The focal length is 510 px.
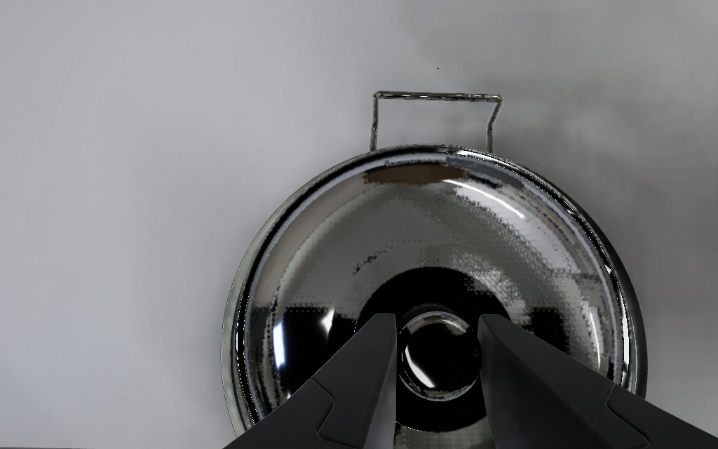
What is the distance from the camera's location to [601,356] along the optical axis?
113 mm

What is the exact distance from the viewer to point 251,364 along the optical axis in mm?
119

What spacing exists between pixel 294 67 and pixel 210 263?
0.069 metres

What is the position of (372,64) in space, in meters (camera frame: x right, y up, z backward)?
(0.004, 0.052, -0.164)

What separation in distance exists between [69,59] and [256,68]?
6.3 cm

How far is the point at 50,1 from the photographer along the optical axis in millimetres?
170

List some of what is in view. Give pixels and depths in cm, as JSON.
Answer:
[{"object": "small steel pot", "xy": [243, 419], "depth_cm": 12.1}]

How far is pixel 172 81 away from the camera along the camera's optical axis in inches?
6.56

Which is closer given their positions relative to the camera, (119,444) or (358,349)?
(358,349)

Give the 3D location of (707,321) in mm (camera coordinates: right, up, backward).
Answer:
(106, -30, -155)

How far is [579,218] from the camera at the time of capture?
0.119 m

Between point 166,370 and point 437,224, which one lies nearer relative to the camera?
point 437,224

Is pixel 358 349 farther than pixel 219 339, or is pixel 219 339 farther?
pixel 219 339

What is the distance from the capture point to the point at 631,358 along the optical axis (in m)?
0.117

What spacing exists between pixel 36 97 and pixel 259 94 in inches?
2.93

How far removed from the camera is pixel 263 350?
0.117 meters

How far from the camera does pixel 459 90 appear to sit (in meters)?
0.162

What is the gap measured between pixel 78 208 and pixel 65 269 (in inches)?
0.79
